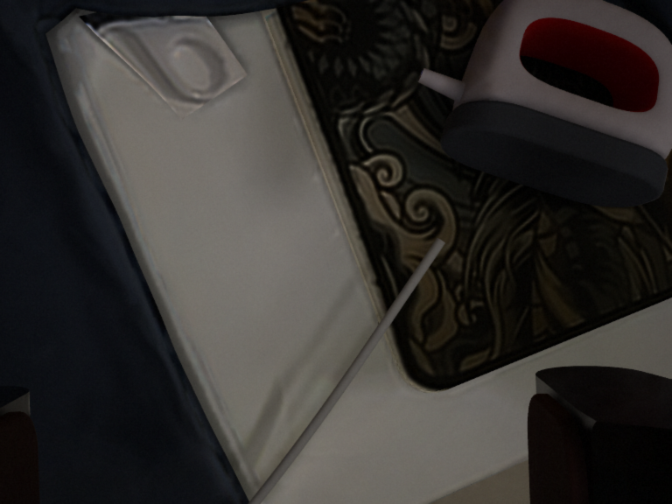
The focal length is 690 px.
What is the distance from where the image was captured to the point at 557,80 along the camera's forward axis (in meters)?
0.364

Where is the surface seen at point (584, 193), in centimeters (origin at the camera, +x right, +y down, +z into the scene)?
(12.5, -2.9, 34.6)

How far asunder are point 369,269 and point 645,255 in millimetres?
150

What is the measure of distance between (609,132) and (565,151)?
2.4 cm

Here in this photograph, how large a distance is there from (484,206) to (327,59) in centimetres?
11.1

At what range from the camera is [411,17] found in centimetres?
35.6

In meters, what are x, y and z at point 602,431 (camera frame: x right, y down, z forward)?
(0.037, 0.025, 0.095)

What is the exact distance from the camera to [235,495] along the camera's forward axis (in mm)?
348

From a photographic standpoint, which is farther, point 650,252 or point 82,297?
point 650,252

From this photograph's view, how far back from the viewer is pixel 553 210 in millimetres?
366

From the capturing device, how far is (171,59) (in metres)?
0.345

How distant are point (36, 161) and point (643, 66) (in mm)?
294

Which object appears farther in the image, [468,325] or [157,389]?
[468,325]

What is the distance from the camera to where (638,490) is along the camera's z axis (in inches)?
3.66

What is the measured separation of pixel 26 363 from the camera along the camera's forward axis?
13.33 inches

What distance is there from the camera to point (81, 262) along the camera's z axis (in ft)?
1.111

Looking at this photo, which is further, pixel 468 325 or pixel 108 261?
pixel 468 325
